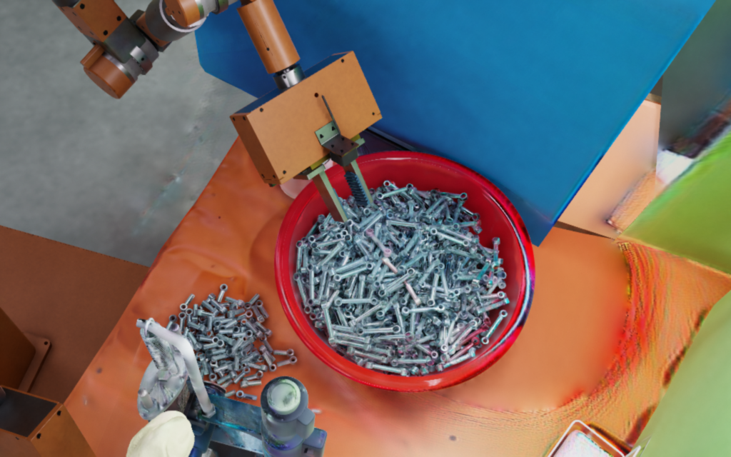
### Which of the two, pixel (323, 398) or pixel (150, 451), is further from the camera?
pixel (323, 398)

### Looking at this photo, what's the depth of pixel (390, 333) in centimeters?
106.6

### Depth estimate for pixel (408, 276), please. Report lengths in centimeters.
103.4

### For pixel (672, 11) and pixel (296, 302), whose distance to the camera is larger?
pixel (296, 302)

